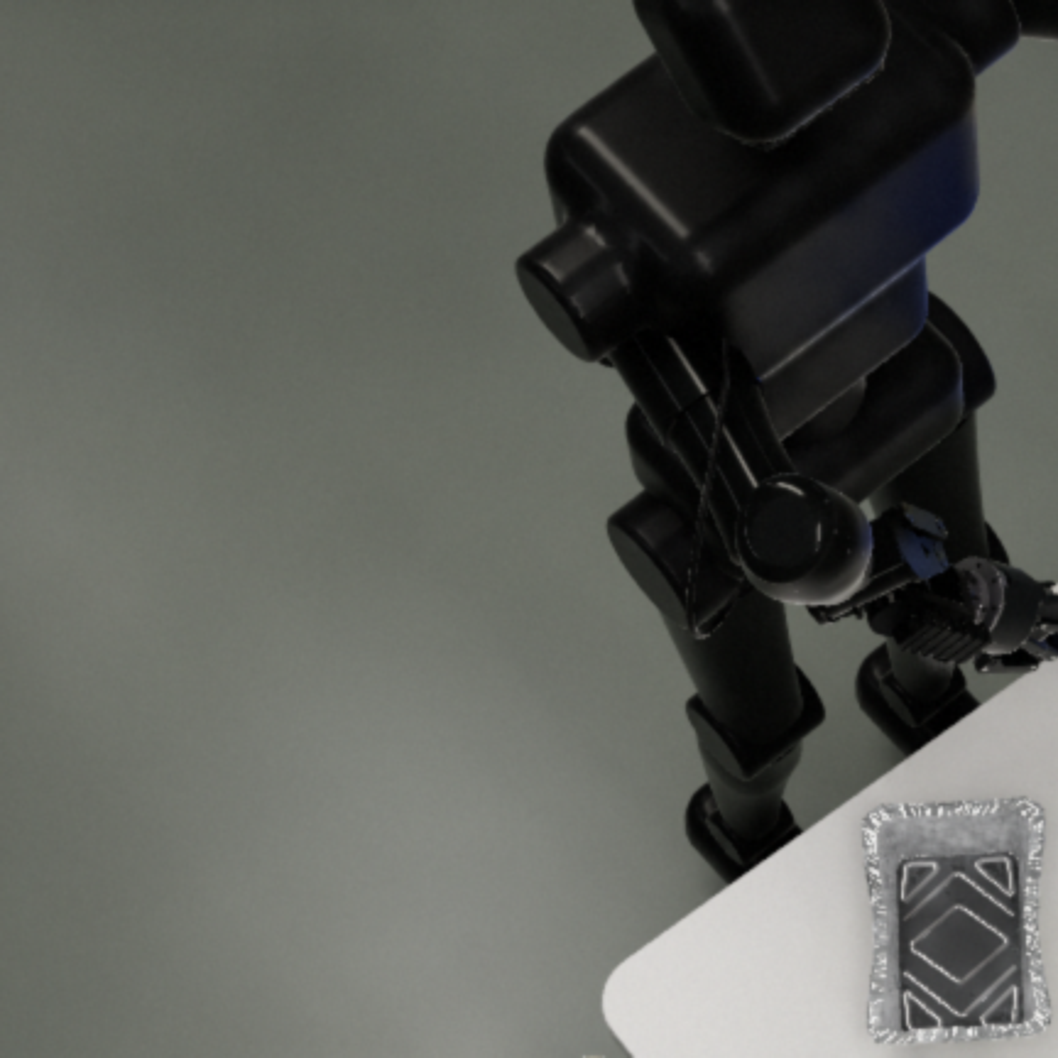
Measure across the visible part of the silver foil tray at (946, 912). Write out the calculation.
Real size ≈ 14.0 cm
Opposite edges: (871, 924), (1038, 918)
Size in pixels = √((1038 - 871)² + (924 - 918)²) = 167 px
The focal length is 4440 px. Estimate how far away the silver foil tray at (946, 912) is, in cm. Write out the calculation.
Distance = focal length × real size / size in pixels = 4440 × 14.0 / 167 = 372.2 cm
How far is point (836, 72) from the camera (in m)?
3.154
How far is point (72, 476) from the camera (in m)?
4.994
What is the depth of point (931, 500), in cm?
402.5
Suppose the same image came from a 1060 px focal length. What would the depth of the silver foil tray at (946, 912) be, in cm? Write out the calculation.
Distance = focal length × real size / size in pixels = 1060 × 14.0 / 167 = 88.9 cm
